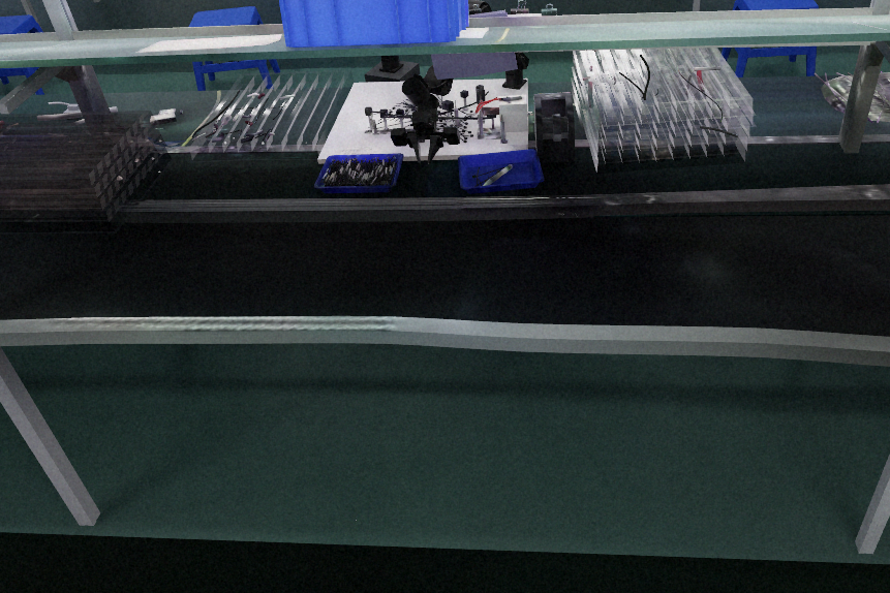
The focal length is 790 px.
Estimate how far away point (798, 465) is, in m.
2.274
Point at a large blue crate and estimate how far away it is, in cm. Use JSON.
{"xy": [350, 5], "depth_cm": 178.5}
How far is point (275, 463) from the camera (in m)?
2.400
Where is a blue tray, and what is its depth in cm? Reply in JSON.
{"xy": [526, 168], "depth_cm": 220.0}
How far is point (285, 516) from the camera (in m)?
2.249
